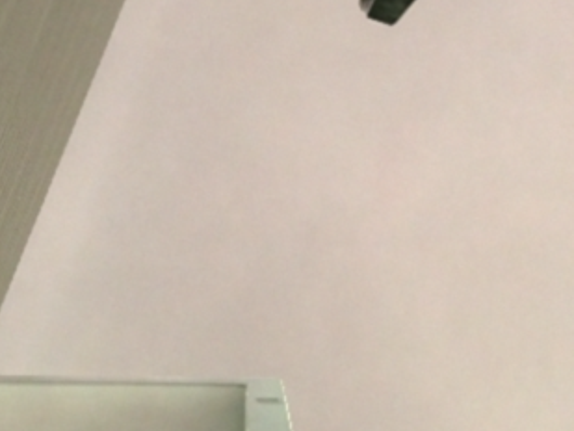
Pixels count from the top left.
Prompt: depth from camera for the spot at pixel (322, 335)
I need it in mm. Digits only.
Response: 575

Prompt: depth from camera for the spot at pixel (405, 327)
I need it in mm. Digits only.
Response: 571

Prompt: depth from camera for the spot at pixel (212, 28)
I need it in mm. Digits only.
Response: 618

